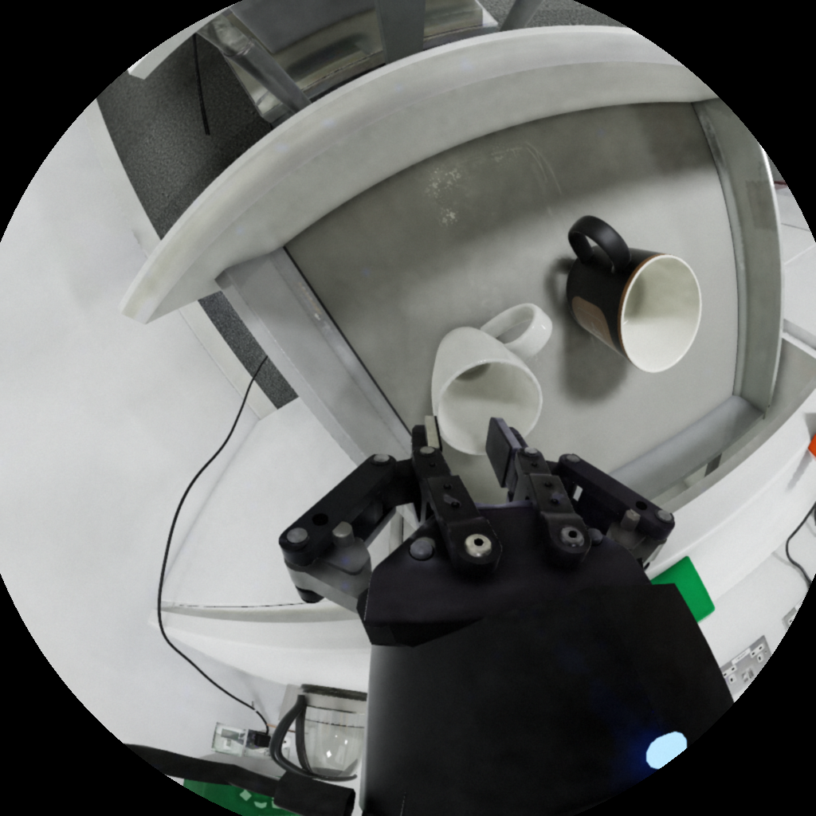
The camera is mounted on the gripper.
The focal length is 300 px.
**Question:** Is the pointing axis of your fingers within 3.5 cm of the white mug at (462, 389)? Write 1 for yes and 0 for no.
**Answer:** 1

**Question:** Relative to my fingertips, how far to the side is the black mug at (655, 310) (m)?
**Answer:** right: 0.193

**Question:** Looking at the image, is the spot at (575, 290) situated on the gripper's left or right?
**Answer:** right

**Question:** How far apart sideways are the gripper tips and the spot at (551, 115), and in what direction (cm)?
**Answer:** right: 8.9

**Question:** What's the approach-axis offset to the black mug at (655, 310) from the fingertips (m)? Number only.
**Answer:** 0.073

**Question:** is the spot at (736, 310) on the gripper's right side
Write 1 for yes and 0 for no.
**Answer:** 1

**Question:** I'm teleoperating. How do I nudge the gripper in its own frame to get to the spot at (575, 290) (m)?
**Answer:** right: 0.109, up: 0.087, forward: 0.088

